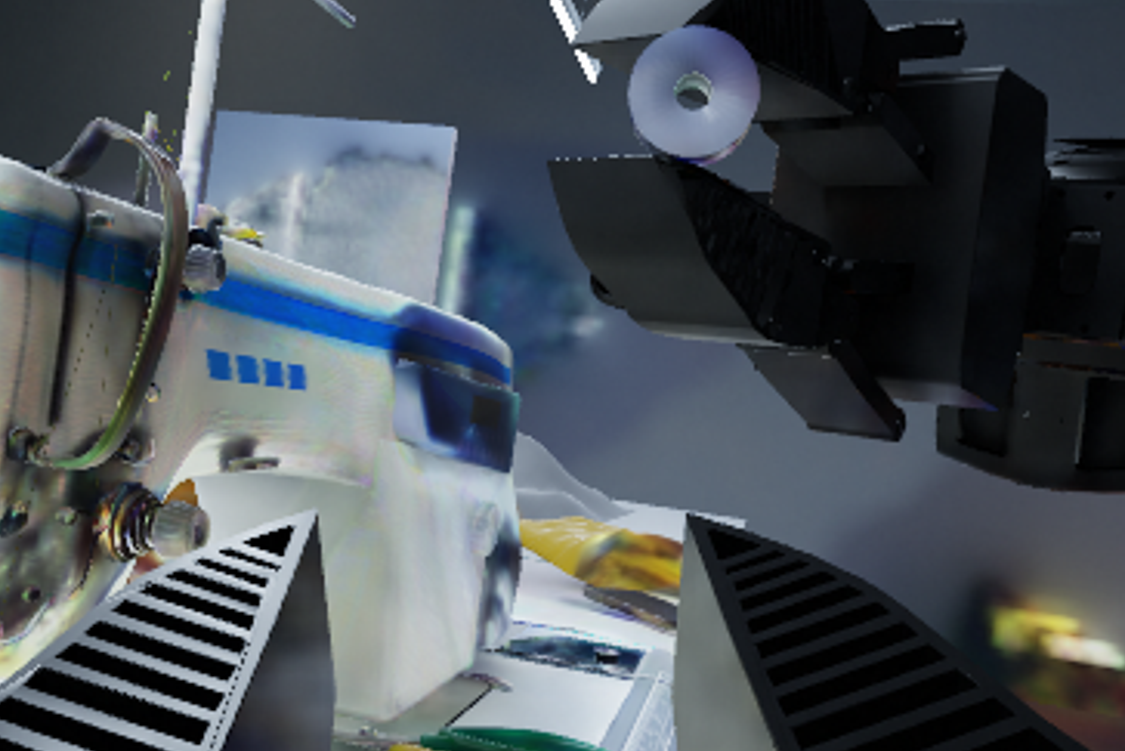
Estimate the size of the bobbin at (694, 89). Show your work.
Physical size ≈ 2.1 cm
Endpoints: (677, 160), (710, 28)
Size in the image = √((710 - 677)² + (160 - 28)²) = 136 px
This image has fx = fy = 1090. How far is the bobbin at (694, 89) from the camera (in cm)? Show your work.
Depth = focal length · physical size / size in the image = 1090 · 2.1 / 136 = 16.8 cm
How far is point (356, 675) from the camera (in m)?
0.58
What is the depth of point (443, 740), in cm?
52.7
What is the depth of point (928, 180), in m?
0.26
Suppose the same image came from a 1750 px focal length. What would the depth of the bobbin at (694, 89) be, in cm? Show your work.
Depth = focal length · physical size / size in the image = 1750 · 2.1 / 136 = 27.0 cm
